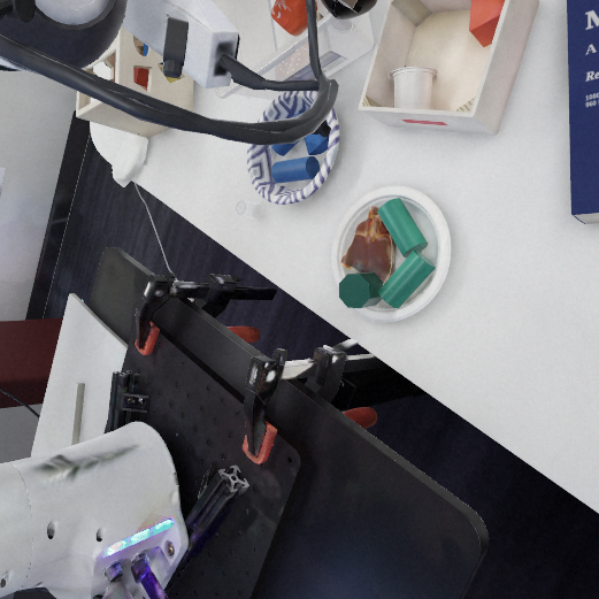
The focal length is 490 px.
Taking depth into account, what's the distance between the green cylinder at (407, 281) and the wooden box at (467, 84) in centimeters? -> 21.6
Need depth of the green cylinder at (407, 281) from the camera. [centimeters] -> 52.4
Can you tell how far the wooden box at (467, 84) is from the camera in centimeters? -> 51.7
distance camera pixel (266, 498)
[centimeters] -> 47.7
